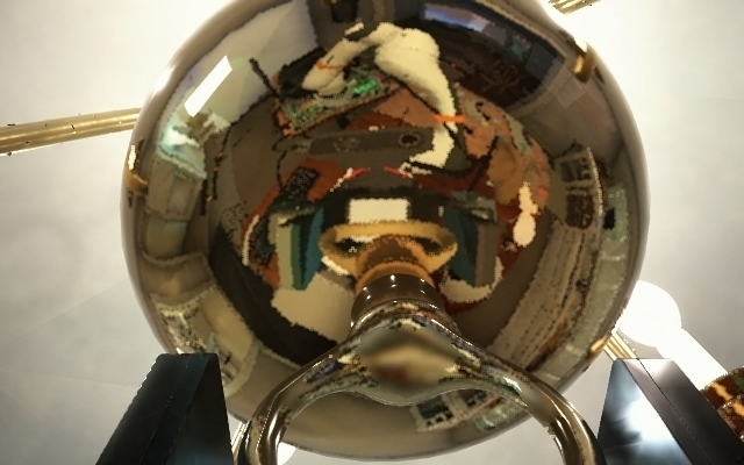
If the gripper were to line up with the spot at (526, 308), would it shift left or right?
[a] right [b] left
a

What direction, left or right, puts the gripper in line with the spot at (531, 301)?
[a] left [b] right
b

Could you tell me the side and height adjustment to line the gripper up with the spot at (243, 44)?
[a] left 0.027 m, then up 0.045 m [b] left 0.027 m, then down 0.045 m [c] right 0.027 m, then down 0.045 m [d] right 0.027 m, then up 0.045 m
a

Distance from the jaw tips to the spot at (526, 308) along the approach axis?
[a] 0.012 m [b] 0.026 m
b

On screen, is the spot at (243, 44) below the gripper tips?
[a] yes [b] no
b

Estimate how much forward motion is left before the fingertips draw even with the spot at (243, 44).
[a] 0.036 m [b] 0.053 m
a

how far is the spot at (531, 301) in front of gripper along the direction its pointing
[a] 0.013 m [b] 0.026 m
b

